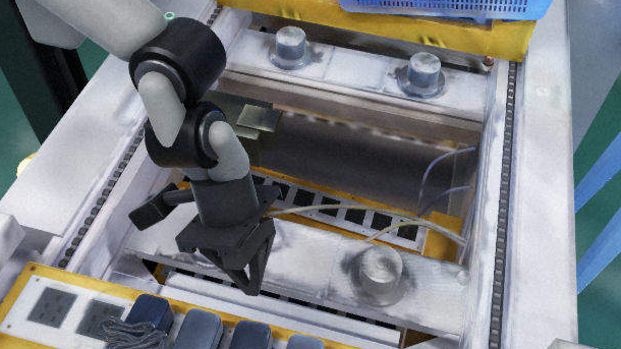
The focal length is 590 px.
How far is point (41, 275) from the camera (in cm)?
67.6
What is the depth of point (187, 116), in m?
0.48
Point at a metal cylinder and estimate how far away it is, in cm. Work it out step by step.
Position in the image: (288, 44)
Edges: (268, 48), (312, 48)
Size in pixels = 312 − 268 = 44 px
True size ≈ 8.3 cm
Distance from the camera = focal length × true size ÷ size in pixels = 590 × 8.3 ÷ 44 = 111.3 cm
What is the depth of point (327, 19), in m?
1.05
